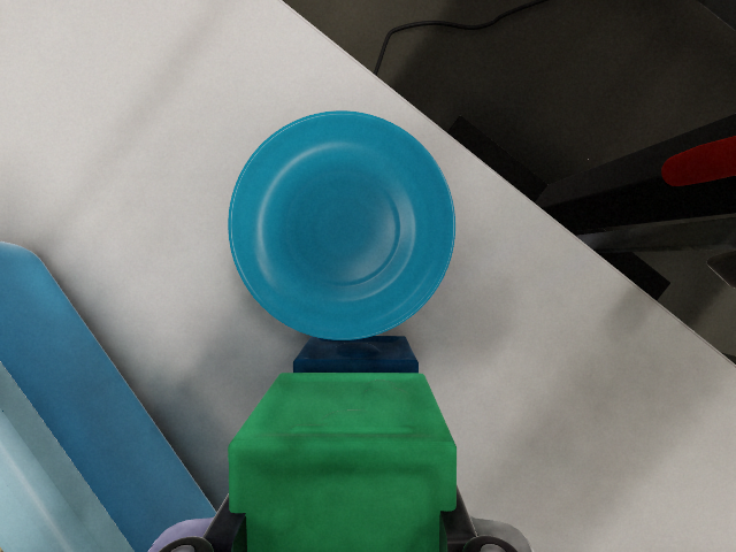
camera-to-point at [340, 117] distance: 0.164 metres
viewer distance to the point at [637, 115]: 0.857 metres
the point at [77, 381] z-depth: 0.184 metres
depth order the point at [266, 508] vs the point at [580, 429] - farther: The point at [580, 429]
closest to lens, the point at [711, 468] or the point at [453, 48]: The point at [711, 468]
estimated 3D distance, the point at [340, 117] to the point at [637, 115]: 0.965 metres
